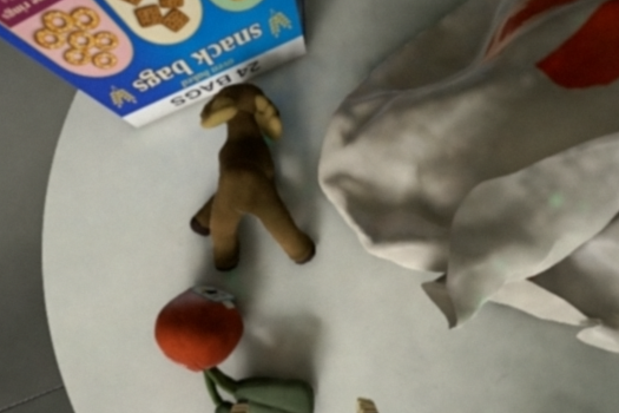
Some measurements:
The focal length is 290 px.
lateral move to align with the brown plush toy seen at (254, 116) (inches) = left by 2.0
three-part fingertip move to the radish plush toy seen at (202, 339) (inches) = left by 3.4, up by 0.6, forward by 3.1
measured fingertip distance to the surface at (192, 364) (inches) = 5.1
axial distance tip to the brown plush toy seen at (254, 116) (inches) = 4.8
the brown plush toy seen at (254, 116) vert. offset from the gripper's centerline, wrist cam (inches) = up by 9.2
